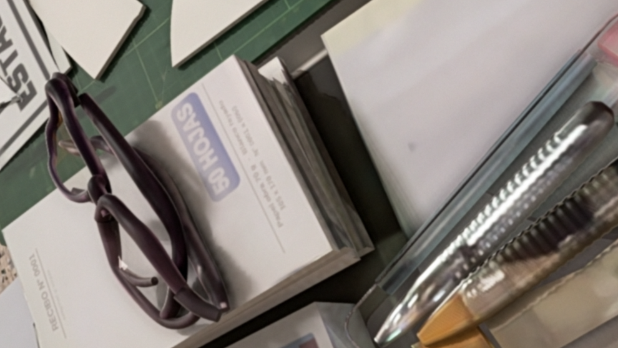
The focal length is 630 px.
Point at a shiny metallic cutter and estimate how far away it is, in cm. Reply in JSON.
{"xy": [562, 152], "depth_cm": 25.4}
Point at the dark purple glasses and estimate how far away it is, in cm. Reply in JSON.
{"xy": [73, 172], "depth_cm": 29.0}
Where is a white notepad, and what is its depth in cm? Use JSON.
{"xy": [303, 166], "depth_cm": 28.3}
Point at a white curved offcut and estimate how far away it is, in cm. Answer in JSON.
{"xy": [94, 17], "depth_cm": 40.6}
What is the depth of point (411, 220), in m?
0.29
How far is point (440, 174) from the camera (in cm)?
29.0
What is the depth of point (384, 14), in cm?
31.0
